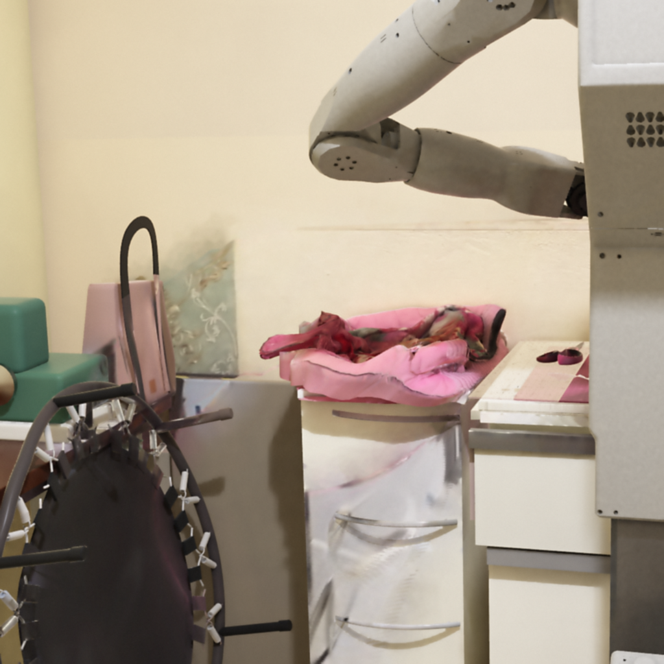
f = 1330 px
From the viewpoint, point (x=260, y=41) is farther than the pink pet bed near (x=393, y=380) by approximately 0.4m.
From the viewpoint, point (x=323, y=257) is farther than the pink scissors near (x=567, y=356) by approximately 0.4m.
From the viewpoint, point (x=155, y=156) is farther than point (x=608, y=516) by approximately 1.1m.
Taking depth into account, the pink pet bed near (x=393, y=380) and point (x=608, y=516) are 0.6m apart.
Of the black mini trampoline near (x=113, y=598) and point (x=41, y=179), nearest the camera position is the black mini trampoline near (x=113, y=598).
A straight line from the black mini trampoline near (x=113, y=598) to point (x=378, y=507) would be 0.5m long.
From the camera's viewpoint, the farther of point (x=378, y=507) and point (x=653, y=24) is point (x=378, y=507).
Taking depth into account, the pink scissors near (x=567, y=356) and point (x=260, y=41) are 1.0m apart.
